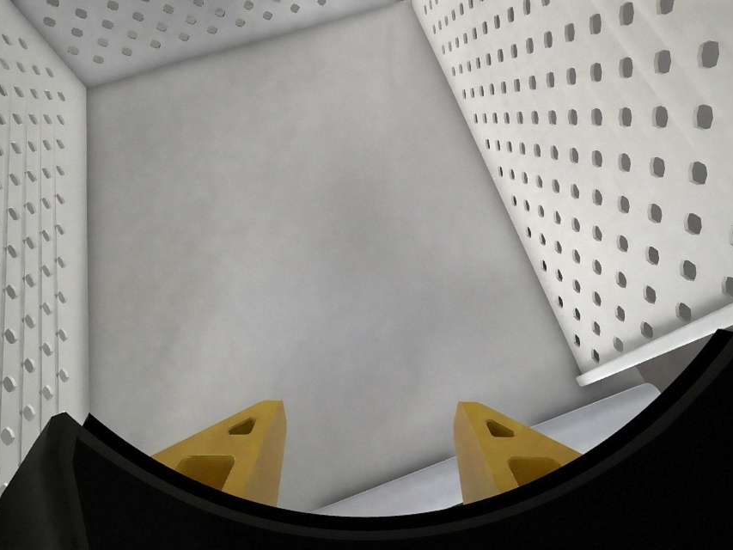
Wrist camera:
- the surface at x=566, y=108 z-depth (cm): 21
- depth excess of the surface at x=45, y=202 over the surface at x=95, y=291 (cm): 7
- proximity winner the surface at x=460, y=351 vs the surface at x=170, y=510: surface at x=170, y=510
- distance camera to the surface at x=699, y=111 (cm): 48
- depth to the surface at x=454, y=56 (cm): 34
